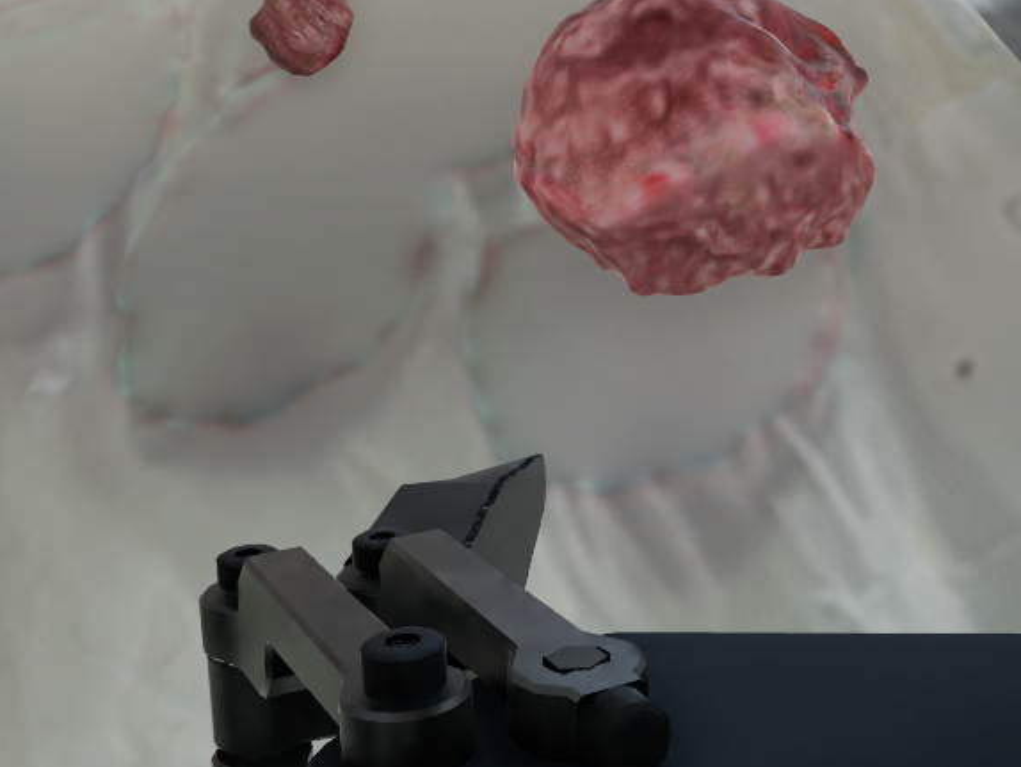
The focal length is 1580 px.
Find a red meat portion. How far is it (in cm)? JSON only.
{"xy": [724, 113], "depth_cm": 32.5}
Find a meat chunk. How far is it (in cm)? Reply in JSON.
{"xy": [290, 8], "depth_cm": 39.8}
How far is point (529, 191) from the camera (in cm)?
34.5
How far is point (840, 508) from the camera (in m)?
0.322
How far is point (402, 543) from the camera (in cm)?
15.0
